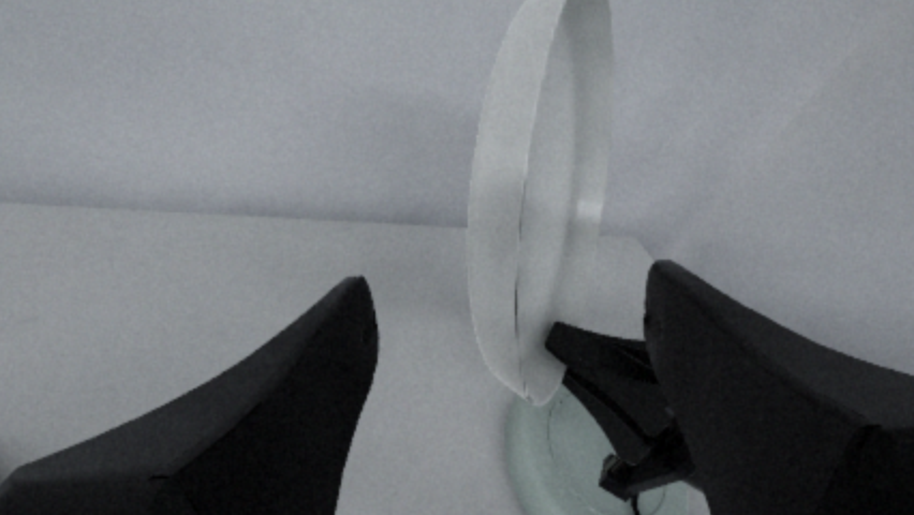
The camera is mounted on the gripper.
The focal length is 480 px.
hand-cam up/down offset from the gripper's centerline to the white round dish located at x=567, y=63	1.4 inches up
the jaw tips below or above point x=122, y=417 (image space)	above
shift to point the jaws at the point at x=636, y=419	2.6 inches right, 4.7 inches down
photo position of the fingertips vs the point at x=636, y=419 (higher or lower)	higher
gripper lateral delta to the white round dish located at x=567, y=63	1.4 inches right
